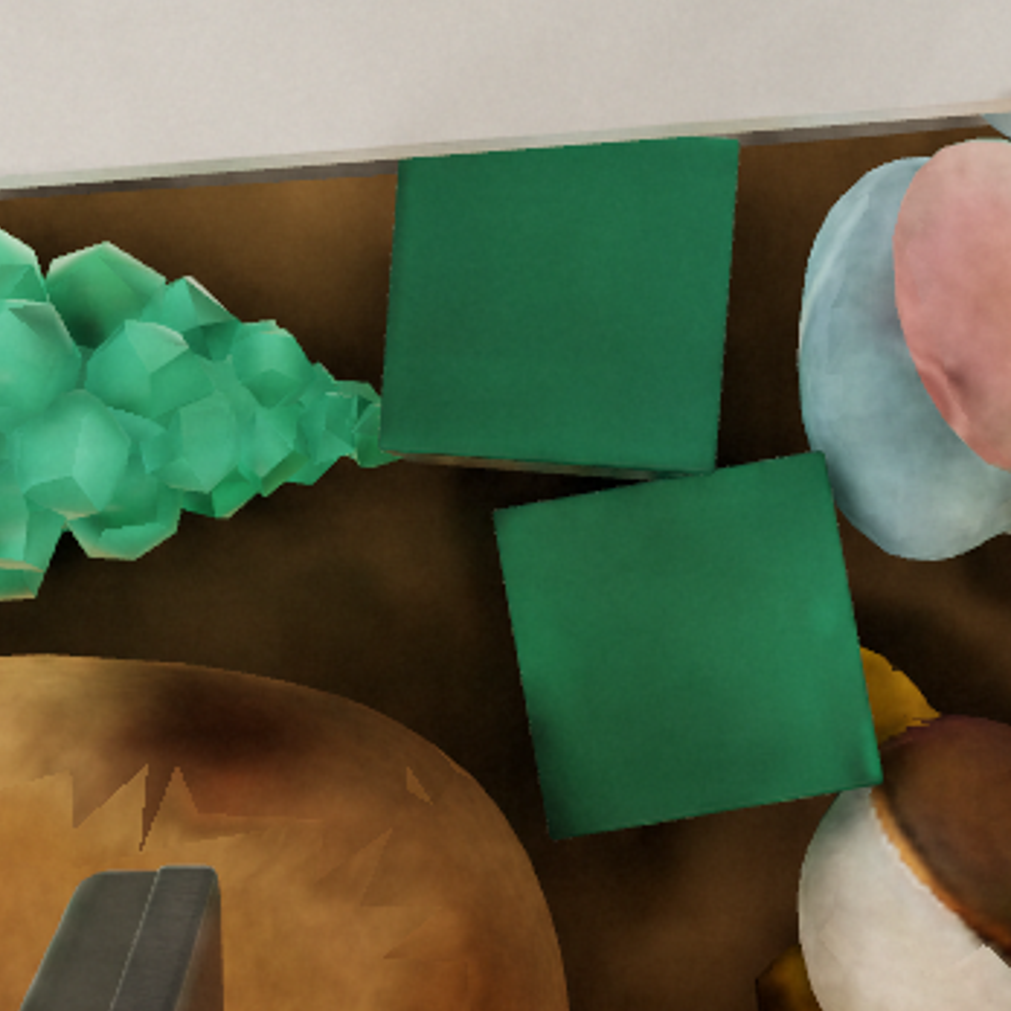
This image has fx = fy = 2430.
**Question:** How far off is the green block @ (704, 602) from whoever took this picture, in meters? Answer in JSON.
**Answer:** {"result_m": 0.210}

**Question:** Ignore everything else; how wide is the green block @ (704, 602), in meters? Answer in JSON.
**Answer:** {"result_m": 0.029}

